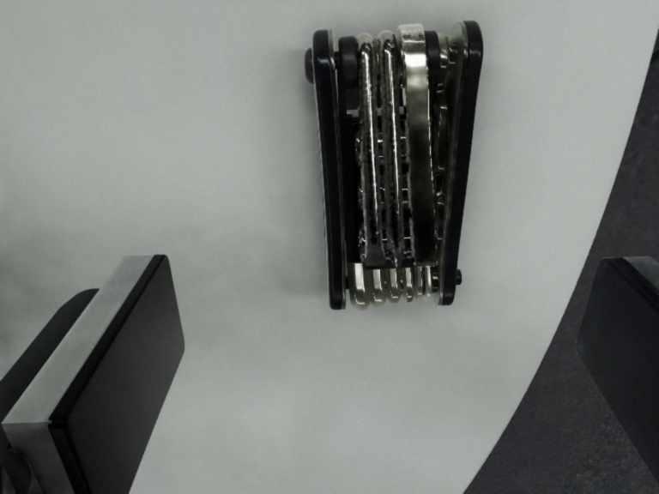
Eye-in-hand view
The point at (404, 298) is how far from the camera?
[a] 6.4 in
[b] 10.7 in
[a] 6.4 in

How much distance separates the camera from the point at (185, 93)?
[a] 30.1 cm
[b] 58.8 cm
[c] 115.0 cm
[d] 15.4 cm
[d] 15.4 cm

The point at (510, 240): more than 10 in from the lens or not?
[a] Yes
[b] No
[b] No

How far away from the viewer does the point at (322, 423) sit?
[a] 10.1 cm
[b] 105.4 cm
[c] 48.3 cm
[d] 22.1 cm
[d] 22.1 cm

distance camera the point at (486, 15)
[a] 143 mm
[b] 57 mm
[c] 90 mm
[a] 143 mm

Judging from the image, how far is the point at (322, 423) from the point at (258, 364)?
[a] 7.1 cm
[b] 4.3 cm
[b] 4.3 cm

